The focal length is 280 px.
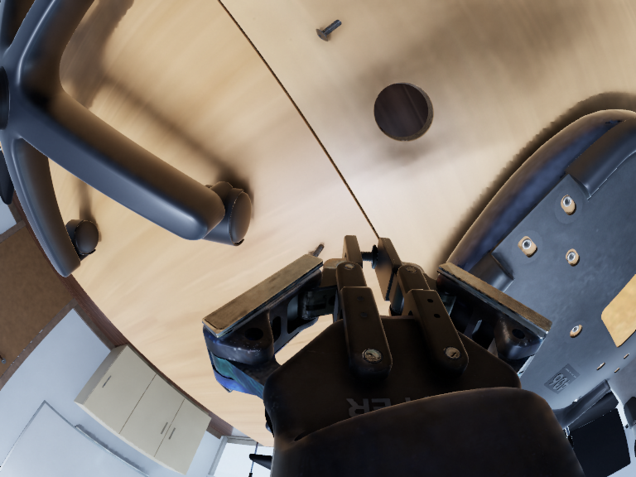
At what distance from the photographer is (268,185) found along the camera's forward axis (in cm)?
27.5

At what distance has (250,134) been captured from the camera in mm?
252

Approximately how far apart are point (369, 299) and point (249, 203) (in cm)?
20.6

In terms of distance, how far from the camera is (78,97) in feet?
0.834

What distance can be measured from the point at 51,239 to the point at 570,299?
606 mm

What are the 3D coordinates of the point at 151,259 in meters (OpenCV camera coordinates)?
(-0.245, 0.031, 0.364)

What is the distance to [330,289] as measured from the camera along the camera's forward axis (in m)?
0.120

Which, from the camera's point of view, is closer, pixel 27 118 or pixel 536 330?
pixel 536 330

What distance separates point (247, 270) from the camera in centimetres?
33.5

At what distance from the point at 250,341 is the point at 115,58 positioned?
35.9 cm

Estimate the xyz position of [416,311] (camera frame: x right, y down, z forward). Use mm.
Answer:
(35, 26, 95)

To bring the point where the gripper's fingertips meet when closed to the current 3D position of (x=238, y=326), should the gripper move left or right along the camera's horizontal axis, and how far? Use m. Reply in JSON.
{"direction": "left", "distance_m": 0.054}

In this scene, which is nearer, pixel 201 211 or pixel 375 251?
pixel 375 251

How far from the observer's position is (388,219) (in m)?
0.270

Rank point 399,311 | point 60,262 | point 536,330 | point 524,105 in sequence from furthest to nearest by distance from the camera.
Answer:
point 60,262
point 524,105
point 399,311
point 536,330

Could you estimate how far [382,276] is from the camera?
153 mm

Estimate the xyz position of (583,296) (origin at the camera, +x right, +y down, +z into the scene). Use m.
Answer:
(0.260, 0.057, 0.186)

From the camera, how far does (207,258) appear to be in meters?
0.339

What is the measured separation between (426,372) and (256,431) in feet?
2.489

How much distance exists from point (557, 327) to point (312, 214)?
285mm

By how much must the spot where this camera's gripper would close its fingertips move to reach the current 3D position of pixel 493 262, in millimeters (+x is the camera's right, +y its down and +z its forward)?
(113, 12, 26)

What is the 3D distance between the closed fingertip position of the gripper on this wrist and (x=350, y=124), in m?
0.123

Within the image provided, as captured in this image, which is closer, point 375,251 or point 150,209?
point 375,251

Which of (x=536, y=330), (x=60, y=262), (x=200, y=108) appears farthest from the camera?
(x=60, y=262)

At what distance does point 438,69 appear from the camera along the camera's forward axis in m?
0.193

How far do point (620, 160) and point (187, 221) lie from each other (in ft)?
1.146

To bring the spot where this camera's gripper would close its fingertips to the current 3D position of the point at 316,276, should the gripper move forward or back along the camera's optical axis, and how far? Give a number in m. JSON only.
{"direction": "back", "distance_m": 0.055}
